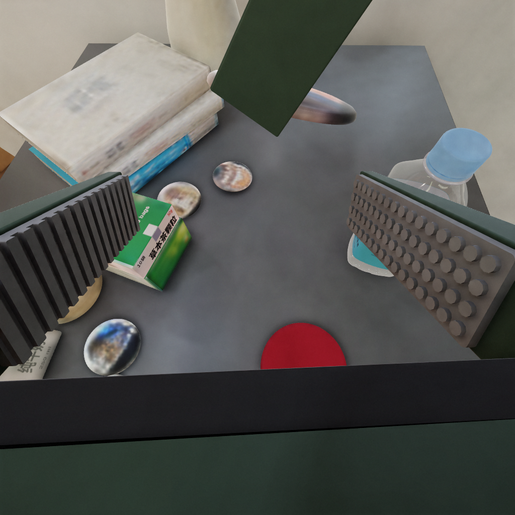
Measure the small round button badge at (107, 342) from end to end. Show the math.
Physical size ≈ 5.7 cm
Endpoints: (94, 329), (130, 365)
Size in pixels = √((130 − 94)² + (365 − 329)²) = 51 px
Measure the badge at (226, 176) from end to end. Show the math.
Physical size ≈ 5.6 cm
Endpoints: (212, 176), (252, 176)
Size in pixels = 252 − 212 = 40 px
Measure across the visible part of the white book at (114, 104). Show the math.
Physical size ≈ 23.6 cm
Endpoints: (37, 149), (195, 59)
Size in pixels = √((195 − 37)² + (149 − 59)²) = 182 px
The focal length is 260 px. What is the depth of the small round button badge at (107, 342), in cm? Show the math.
Depth = focal length × physical size / size in pixels = 260 × 5.7 / 51 = 29.1 cm
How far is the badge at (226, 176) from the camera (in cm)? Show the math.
Depth = focal length × physical size / size in pixels = 260 × 5.6 / 40 = 36.4 cm
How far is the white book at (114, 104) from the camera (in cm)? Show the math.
Depth = focal length × physical size / size in pixels = 260 × 23.6 / 182 = 33.7 cm
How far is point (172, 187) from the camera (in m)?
0.363
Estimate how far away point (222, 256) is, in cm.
32.6
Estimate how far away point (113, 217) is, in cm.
8.4
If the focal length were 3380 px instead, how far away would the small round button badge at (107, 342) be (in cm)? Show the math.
Depth = focal length × physical size / size in pixels = 3380 × 5.7 / 51 = 377.8 cm
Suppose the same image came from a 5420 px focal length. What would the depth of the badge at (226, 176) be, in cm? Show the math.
Depth = focal length × physical size / size in pixels = 5420 × 5.6 / 40 = 758.8 cm
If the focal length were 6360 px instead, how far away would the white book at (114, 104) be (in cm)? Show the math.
Depth = focal length × physical size / size in pixels = 6360 × 23.6 / 182 = 824.7 cm
